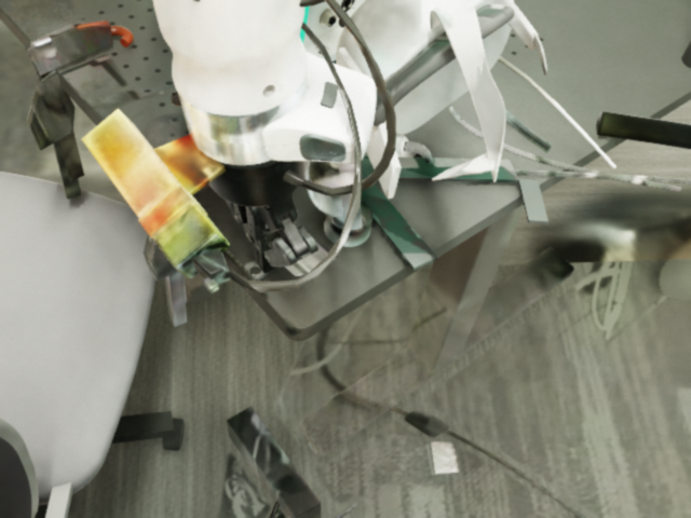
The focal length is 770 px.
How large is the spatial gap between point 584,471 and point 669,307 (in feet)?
1.51

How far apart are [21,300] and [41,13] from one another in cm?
33.1

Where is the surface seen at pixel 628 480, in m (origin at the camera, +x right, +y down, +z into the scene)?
(0.518, 0.405, 1.404)

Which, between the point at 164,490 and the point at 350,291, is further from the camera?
the point at 164,490

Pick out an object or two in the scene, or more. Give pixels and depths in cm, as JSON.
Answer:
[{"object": "green strip", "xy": [415, 244], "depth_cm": 70.7}]

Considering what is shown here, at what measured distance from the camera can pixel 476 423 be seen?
144.3 centimetres

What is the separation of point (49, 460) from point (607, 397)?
3.547 ft

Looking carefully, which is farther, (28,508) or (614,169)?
(614,169)

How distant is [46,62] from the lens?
80.6 centimetres

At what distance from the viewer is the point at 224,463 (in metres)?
1.35

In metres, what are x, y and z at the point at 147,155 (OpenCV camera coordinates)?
(-0.133, -0.069, 0.515)

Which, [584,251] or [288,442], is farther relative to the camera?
[584,251]

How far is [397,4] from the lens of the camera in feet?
1.95

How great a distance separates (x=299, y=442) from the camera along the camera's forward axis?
1.39 metres

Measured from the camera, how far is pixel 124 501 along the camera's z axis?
1.29 meters

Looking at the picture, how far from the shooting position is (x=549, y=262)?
1568 mm

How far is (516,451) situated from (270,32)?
1.15 meters

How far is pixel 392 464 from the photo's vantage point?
4.519 feet
